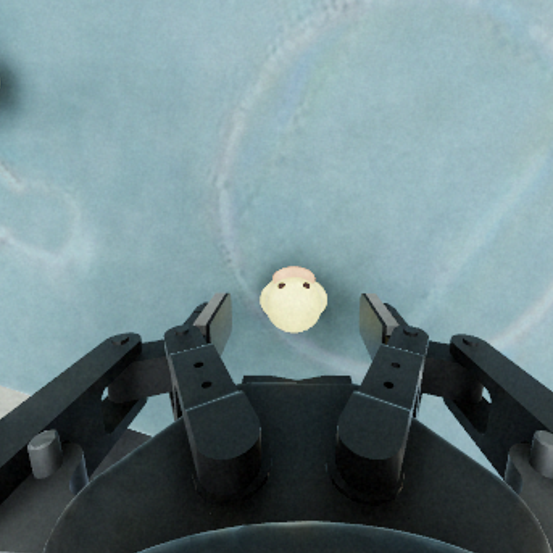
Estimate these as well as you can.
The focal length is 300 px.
wrist cam up-down from the tool axis to point (478,36): Up: 13.7 centimetres.
point (478,36) horizontal side vs hand: Right.
forward distance from fingertips along the tool axis to point (478,36): 2.9 centimetres.
